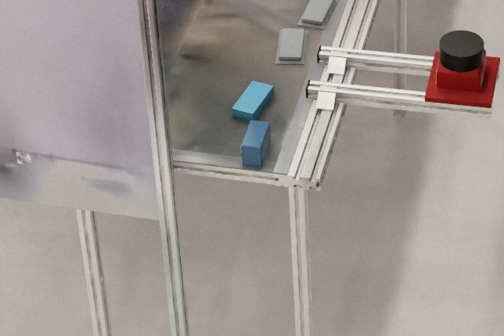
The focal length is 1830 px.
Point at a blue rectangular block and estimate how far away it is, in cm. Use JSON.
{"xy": [253, 155], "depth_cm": 347.1}
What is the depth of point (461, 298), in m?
4.255
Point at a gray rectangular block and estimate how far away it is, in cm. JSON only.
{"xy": [287, 49], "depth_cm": 376.0}
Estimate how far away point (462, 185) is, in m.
4.573
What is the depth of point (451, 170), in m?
4.619
